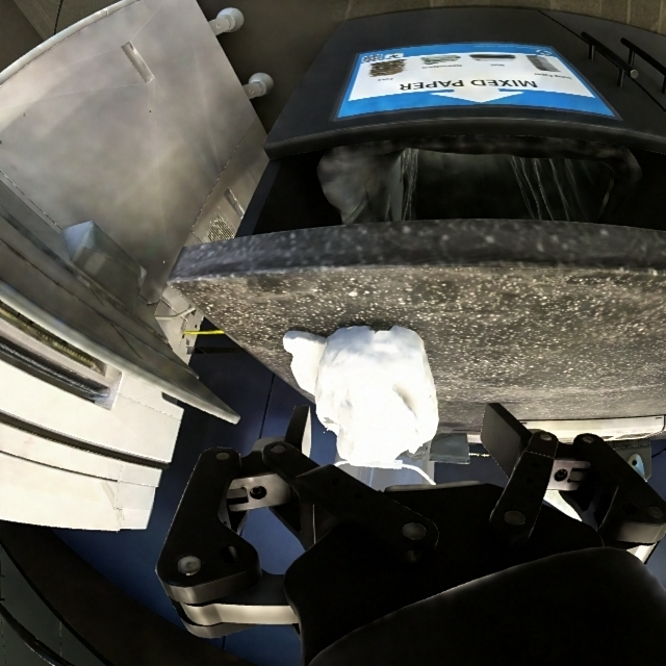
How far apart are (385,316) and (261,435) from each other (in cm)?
70.2

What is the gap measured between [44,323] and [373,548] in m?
0.197

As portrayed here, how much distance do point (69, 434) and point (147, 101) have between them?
622 millimetres

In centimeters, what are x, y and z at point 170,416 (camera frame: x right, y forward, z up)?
(-33.3, 62.0, -17.1)

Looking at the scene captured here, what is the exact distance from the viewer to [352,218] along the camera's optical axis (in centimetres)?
41.2

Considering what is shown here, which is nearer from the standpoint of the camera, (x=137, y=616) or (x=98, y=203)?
(x=98, y=203)

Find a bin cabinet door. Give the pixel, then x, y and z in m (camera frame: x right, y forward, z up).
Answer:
(556,99), at (0.214, 0.218, 0.224)

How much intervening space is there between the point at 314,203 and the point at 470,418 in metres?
0.361

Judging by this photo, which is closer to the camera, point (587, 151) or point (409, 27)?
point (587, 151)

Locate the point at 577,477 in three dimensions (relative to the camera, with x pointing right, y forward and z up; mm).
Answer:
(97, 101, -57)

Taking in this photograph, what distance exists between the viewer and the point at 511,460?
0.121m

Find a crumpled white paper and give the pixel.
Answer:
(396,410)

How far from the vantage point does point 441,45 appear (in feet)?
1.085

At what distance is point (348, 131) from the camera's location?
275mm

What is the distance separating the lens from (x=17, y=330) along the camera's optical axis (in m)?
0.320

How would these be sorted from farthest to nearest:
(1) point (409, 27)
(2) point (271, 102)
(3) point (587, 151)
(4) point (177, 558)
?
(2) point (271, 102) > (1) point (409, 27) > (3) point (587, 151) > (4) point (177, 558)

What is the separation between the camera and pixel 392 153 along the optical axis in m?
0.343

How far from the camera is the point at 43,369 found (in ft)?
1.191

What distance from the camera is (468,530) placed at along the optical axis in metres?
0.071
